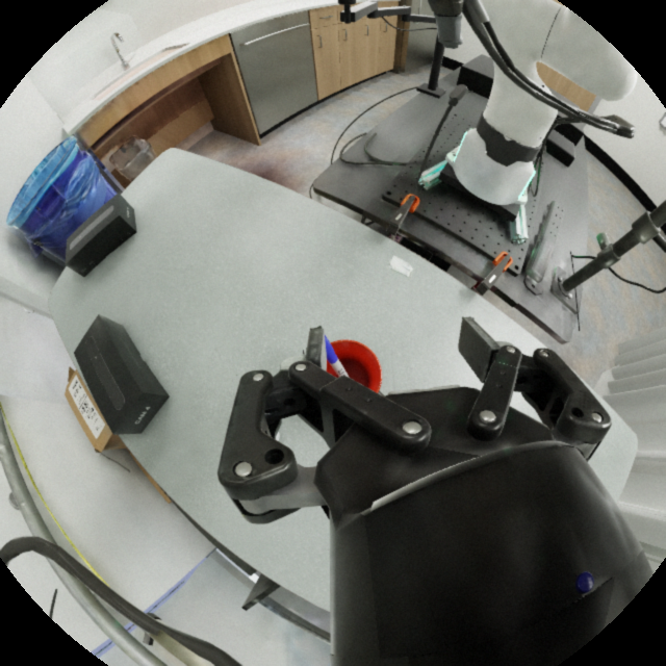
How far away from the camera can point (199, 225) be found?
1.666 feet

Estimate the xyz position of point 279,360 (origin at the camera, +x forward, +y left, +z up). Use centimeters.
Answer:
(42.3, 8.3, -4.3)

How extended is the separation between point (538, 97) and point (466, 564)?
0.705 ft

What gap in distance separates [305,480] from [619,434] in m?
0.707

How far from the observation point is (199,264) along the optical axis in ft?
1.576

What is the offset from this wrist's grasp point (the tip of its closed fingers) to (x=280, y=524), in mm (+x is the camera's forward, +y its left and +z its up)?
(181, 119, -301)

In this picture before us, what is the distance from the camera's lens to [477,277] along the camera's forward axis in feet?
1.452

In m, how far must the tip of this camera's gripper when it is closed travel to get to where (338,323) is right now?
0.264

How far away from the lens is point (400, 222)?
0.419 m

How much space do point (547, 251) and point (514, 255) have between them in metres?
0.091

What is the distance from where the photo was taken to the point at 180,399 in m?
0.414

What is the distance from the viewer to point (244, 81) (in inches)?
42.92

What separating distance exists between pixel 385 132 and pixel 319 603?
0.990 m

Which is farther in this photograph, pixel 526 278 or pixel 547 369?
pixel 526 278

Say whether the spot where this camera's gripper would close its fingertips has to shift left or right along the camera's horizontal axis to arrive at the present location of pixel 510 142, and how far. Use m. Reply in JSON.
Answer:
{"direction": "right", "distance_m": 0.239}

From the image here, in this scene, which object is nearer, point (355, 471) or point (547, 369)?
point (355, 471)

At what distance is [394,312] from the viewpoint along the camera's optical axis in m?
0.434

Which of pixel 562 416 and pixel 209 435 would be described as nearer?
pixel 562 416

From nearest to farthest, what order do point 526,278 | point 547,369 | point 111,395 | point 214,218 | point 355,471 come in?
point 355,471 → point 547,369 → point 111,395 → point 526,278 → point 214,218

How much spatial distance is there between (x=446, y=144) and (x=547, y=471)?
71.9cm

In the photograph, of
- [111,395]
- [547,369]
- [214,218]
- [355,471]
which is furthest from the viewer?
[214,218]

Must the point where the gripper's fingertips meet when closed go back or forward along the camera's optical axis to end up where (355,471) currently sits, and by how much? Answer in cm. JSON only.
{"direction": "back", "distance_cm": 10.2}

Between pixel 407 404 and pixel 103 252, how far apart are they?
74.7 cm

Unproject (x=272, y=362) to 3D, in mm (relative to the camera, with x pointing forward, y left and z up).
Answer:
(423, 95, -46)

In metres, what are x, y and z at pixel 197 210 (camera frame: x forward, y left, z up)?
(0.521, 0.301, 0.271)

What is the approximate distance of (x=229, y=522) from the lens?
355 millimetres

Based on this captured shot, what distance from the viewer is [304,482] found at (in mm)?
74
